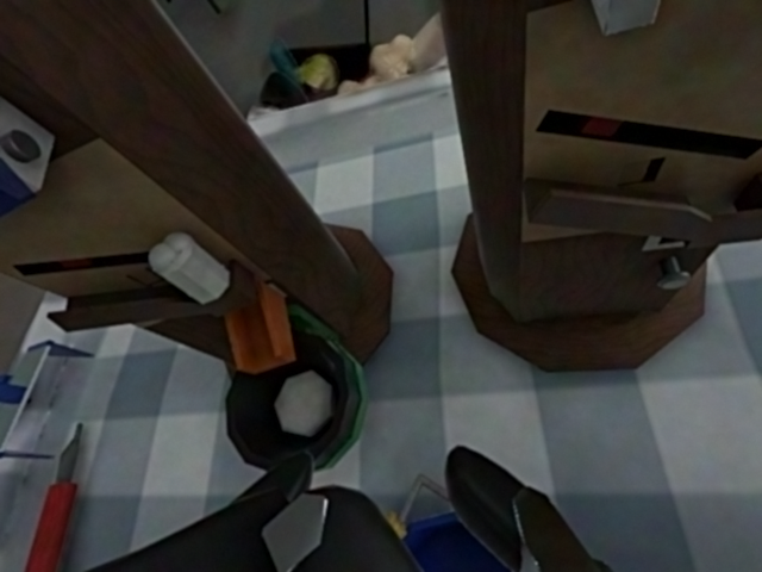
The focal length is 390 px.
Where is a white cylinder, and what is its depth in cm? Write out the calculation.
Location: (167, 255)
Edges: (160, 243), (221, 295)
Size in pixels = √((221 - 160)² + (295 - 243)²) = 80 px
Actual size ≈ 2.9 cm
Distance from the camera = focal length · actual size / size in pixels = 390 · 2.9 / 80 = 14.1 cm
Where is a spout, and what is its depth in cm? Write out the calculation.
Location: (258, 336)
Edges: (228, 334), (287, 320)
Size in pixels = √((287 - 228)² + (334 - 320)²) = 61 px
Actual size ≈ 2.7 cm
Distance from the camera = focal length · actual size / size in pixels = 390 · 2.7 / 61 = 17.3 cm
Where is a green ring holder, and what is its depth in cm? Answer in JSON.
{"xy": [303, 322], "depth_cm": 21.1}
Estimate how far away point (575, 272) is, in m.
0.175
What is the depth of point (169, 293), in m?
0.167
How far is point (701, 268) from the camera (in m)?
0.227
